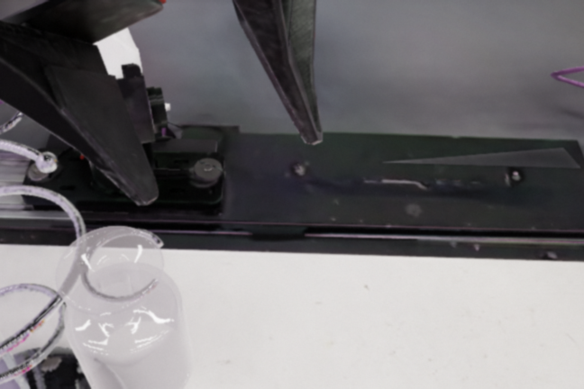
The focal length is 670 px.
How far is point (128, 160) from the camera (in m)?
0.29
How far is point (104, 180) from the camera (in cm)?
65.9
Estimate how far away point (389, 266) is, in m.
0.67
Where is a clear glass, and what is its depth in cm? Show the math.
Pixel: (151, 324)
Endpoints: (64, 324), (182, 299)
Size in the image = √((182 - 64)² + (324 - 299)²) = 121 px
Actual size ≈ 6.7 cm
Depth = focal length · actual size / size in the image = 670 · 6.7 / 121 = 37.1 cm
